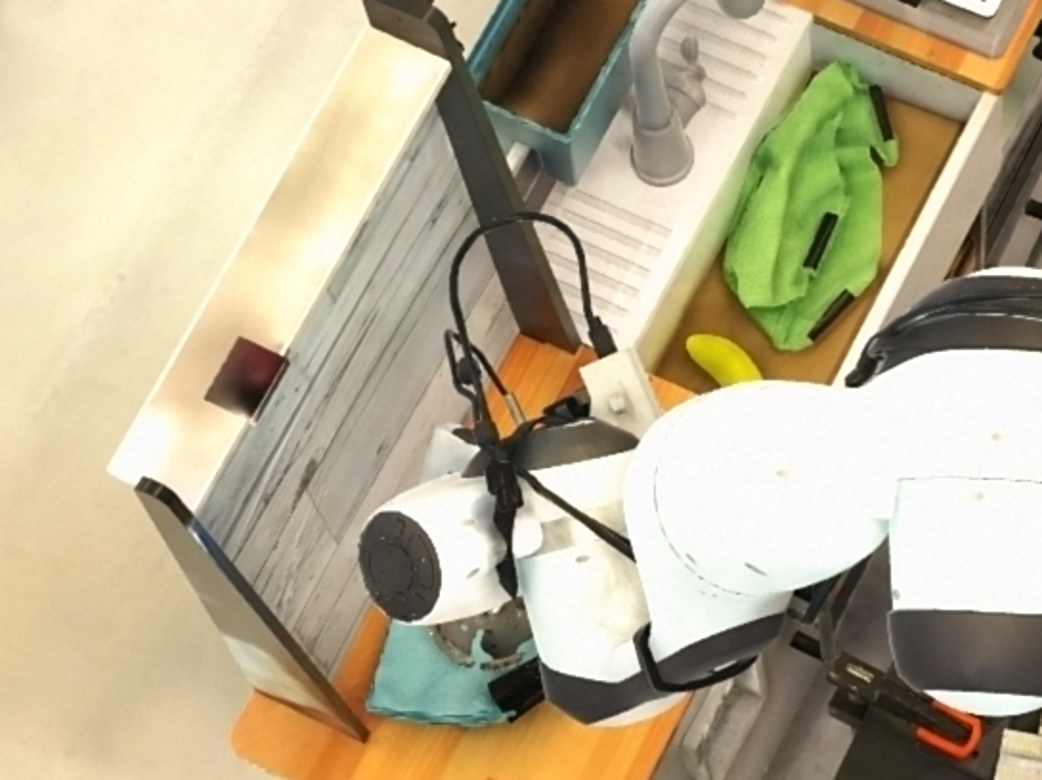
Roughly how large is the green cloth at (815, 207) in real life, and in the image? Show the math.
Real size ≈ 23.5 cm
Endpoints: (772, 341), (860, 72)
Apparent size = √((860 - 772)² + (341 - 72)²) = 283 px
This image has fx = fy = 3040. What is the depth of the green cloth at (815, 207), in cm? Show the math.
Depth = focal length · real size / apparent size = 3040 · 23.5 / 283 = 252.4 cm
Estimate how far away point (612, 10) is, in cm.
228.5
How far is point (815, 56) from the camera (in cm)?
245.6
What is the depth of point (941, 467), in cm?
145.9
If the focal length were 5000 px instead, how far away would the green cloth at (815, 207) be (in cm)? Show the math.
Depth = focal length · real size / apparent size = 5000 · 23.5 / 283 = 415.2 cm
